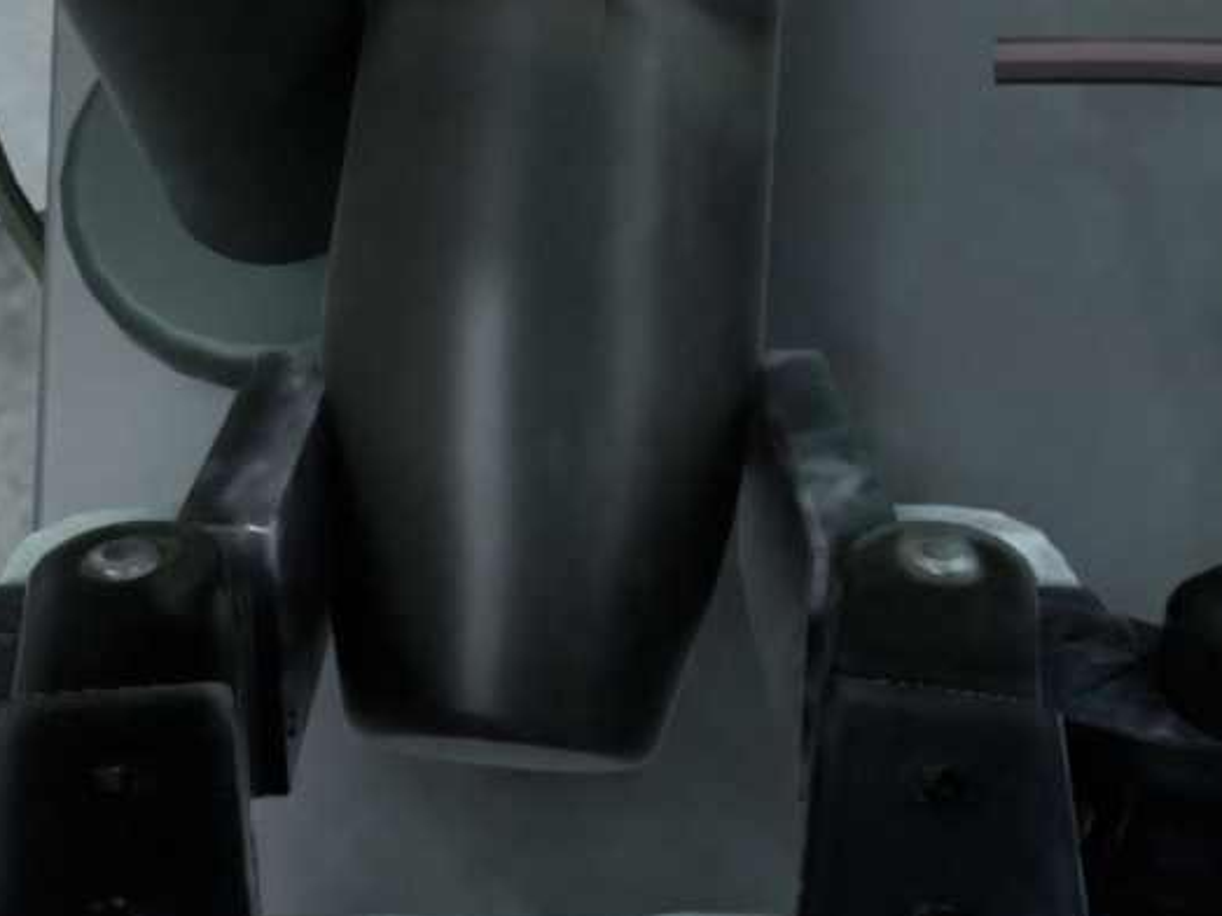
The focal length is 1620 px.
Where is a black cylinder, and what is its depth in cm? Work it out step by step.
Pixel: (580, 94)
Edge pixels: (360, 54), (777, 82)
Size in the image = √((777 − 360)² + (82 − 54)²) = 418 px
Physical size ≈ 3.7 cm
Distance = focal length × physical size ÷ size in the image = 1620 × 3.7 ÷ 418 = 14.3 cm
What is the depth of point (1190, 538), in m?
0.176
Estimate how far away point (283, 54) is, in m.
0.143
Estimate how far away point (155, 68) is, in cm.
14.1
